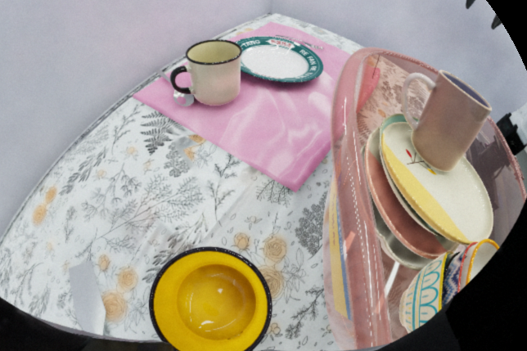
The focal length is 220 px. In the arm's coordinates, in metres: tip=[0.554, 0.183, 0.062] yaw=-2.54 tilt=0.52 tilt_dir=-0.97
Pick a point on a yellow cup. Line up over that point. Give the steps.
Yellow cup: pixel (199, 320)
Where the gripper would land: (225, 311)
Gap right in the picture ≈ -0.027 m
Gap up in the picture ≈ -0.012 m
Picture right, in the arm's axes = (cos(yaw), sin(yaw)) = (cos(-2.54), sin(-2.54)) = (-0.824, -0.566)
Picture up, in the arm's axes = (-sin(yaw), cos(yaw)) = (0.566, -0.824)
Move = gap right × picture right + gap up × picture up = -0.027 × (-0.824, -0.566) + (-0.012) × (0.566, -0.824) = (0.015, 0.025) m
Target = tip + move = (0.554, 0.183) + (0.015, 0.025) = (0.569, 0.208) m
Distance to move = √(0.015² + 0.025²) = 0.029 m
Lined up before moving (within 0.02 m)? 0.029 ≥ 0.02, so no
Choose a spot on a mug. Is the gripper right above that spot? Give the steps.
Mug: pixel (466, 118)
Where the gripper would land: (225, 311)
Gap right in the picture ≈ 0.269 m
Gap up in the picture ≈ 0.156 m
Picture right, in the arm's axes = (cos(yaw), sin(yaw)) = (cos(-2.54), sin(-2.54)) = (-0.824, -0.566)
Picture up, in the arm's axes = (-sin(yaw), cos(yaw)) = (0.566, -0.824)
Move = gap right × picture right + gap up × picture up = 0.269 × (-0.824, -0.566) + 0.156 × (0.566, -0.824) = (-0.133, -0.281) m
Target = tip + move = (0.554, 0.183) + (-0.133, -0.281) = (0.421, -0.098) m
Distance to move = √((-0.133)² + (-0.281)²) = 0.311 m
Lined up (within 0.02 m)? 0.311 ≥ 0.02, so no
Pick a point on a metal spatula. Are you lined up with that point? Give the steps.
Metal spatula: pixel (87, 298)
Where the gripper would land: (225, 311)
Gap right in the picture ≈ -0.172 m
Gap up in the picture ≈ -0.007 m, after correcting for the viewing angle (in raw pixels, the point is above the landing spot)
Picture right, in the arm's axes = (cos(yaw), sin(yaw)) = (cos(-2.54), sin(-2.54)) = (-0.824, -0.566)
Picture up, in the arm's axes = (-sin(yaw), cos(yaw)) = (0.566, -0.824)
Move = gap right × picture right + gap up × picture up = -0.172 × (-0.824, -0.566) + (-0.007) × (0.566, -0.824) = (0.138, 0.103) m
Target = tip + move = (0.554, 0.183) + (0.138, 0.103) = (0.692, 0.286) m
Distance to move = √(0.138² + 0.103²) = 0.172 m
Lined up (within 0.02 m)? 0.172 ≥ 0.02, so no
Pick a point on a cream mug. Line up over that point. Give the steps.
Cream mug: pixel (207, 82)
Where the gripper would land: (225, 311)
Gap right in the picture ≈ -0.032 m
Gap up in the picture ≈ 0.293 m
Picture right, in the arm's axes = (cos(yaw), sin(yaw)) = (cos(-2.54), sin(-2.54)) = (-0.824, -0.566)
Picture up, in the arm's axes = (-sin(yaw), cos(yaw)) = (0.566, -0.824)
Move = gap right × picture right + gap up × picture up = -0.032 × (-0.824, -0.566) + 0.293 × (0.566, -0.824) = (0.192, -0.223) m
Target = tip + move = (0.554, 0.183) + (0.192, -0.223) = (0.746, -0.040) m
Distance to move = √(0.192² + (-0.223)²) = 0.294 m
Lined up before moving (within 0.02 m)? 0.294 ≥ 0.02, so no
